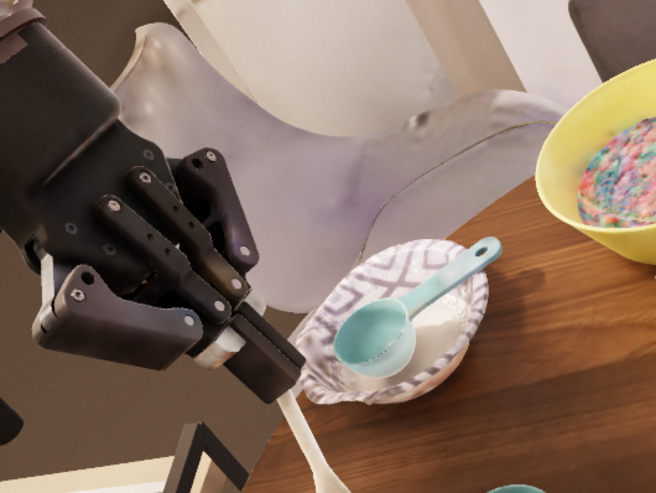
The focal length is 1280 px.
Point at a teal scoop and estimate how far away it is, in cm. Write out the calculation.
Location: (388, 337)
Endpoints: (349, 368), (474, 244)
Apparent size = sqrt((474 - 349)^2 + (368 - 244)^2) = 176 px
Physical size ≈ 12.2 cm
Depth = focal length * physical size / apparent size = 1280 * 12.2 / 176 = 88.7 cm
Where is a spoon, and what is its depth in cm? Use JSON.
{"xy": [291, 406], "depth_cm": 53.7}
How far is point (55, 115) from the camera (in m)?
0.478
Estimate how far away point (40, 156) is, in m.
0.474
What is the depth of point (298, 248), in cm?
218.0
